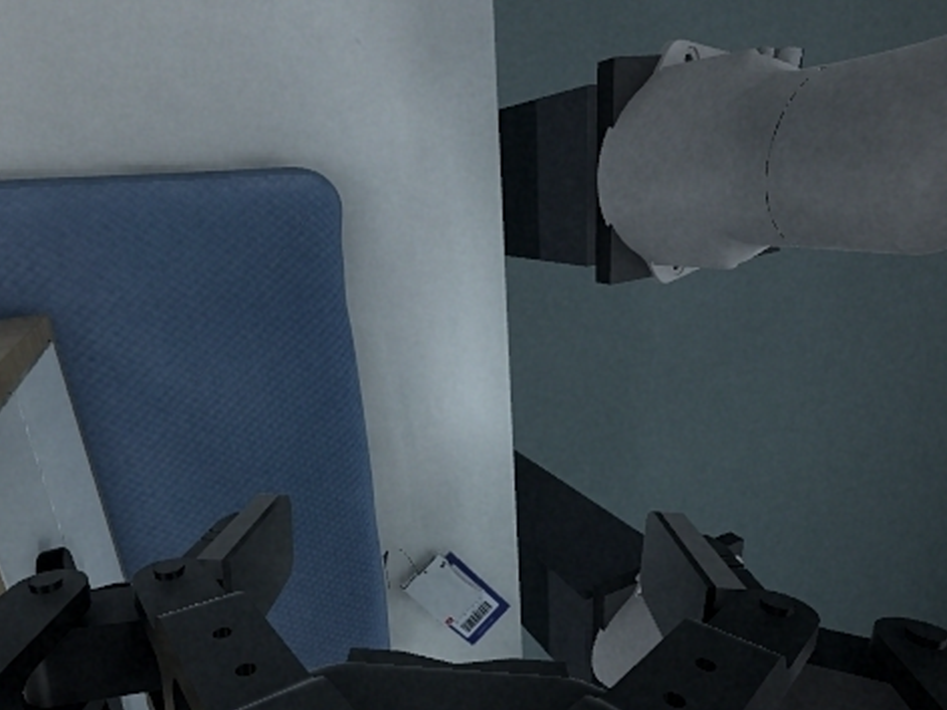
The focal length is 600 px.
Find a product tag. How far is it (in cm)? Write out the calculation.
Pixel: (473, 616)
Edge pixels: (434, 619), (475, 573)
Apparent size = √((475 - 434)² + (619 - 573)²) = 62 px
True size ≈ 5.9 cm
Distance = focal length × true size / apparent size = 600 × 5.9 / 62 = 57.1 cm
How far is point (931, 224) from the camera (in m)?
0.315
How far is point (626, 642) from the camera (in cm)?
64.0
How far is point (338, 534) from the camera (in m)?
0.461
